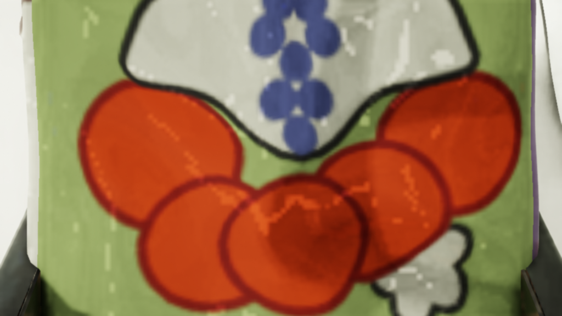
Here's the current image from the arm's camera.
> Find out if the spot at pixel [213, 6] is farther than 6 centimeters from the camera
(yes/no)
Yes
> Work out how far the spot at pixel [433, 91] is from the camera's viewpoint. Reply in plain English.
It's about 9.2 centimeters away.
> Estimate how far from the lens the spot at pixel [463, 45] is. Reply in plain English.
I'd say 9.3 centimeters.
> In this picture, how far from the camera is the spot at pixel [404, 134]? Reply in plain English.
Roughly 9.2 centimeters.
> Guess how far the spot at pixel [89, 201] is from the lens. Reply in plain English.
Roughly 9.1 centimeters.
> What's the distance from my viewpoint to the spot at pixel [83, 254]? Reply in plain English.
About 9.1 centimeters from the camera.
